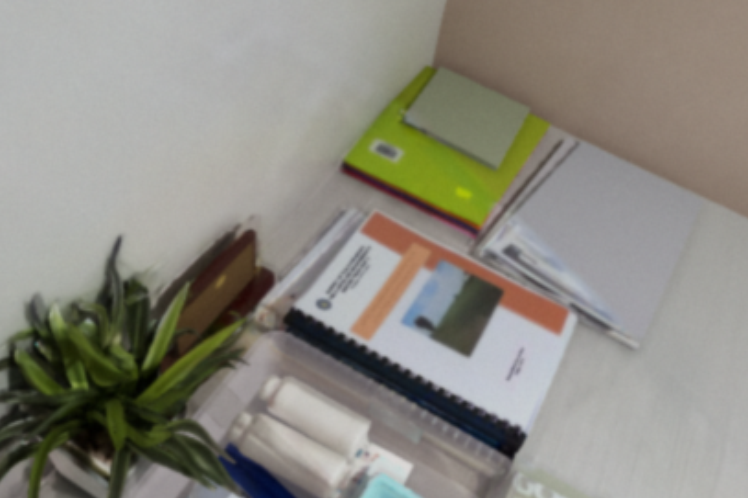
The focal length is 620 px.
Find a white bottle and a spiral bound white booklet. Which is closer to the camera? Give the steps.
White bottle: pixel (285, 392), depth ≈ 64.8 cm
Spiral bound white booklet: pixel (515, 340), depth ≈ 75.8 cm
Compare the depths: 64.8 < 75.8
Closer to the camera: white bottle
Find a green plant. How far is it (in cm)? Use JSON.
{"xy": [72, 425], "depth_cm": 49.6}
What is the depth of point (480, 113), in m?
1.03
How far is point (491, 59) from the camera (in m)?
1.07
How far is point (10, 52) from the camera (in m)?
0.35
